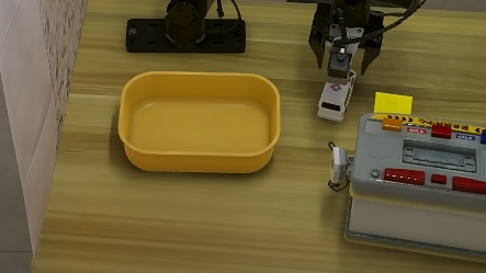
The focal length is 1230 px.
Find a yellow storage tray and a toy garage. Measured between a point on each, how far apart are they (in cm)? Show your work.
Yellow storage tray: at (187, 138), depth ≈ 192.4 cm
Toy garage: at (450, 182), depth ≈ 166.2 cm
Difference across the image ≈ 35.5 cm
Depth difference = 192.4 - 166.2 = 26.2 cm
Distance = √(difference across the image² + depth difference²) = √(35.5² + 26.2²) = 44.1 cm
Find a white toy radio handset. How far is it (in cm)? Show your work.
Location: (340, 172)
Opposite edges: (340, 146), (340, 183)
Size in pixels = 183 - 146 = 37 px
Physical size ≈ 5.2 cm
Depth = focal length × physical size / size in pixels = 1230 × 5.2 / 37 = 172.9 cm
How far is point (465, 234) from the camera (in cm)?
173.5
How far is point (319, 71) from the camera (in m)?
2.011
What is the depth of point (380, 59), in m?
2.026
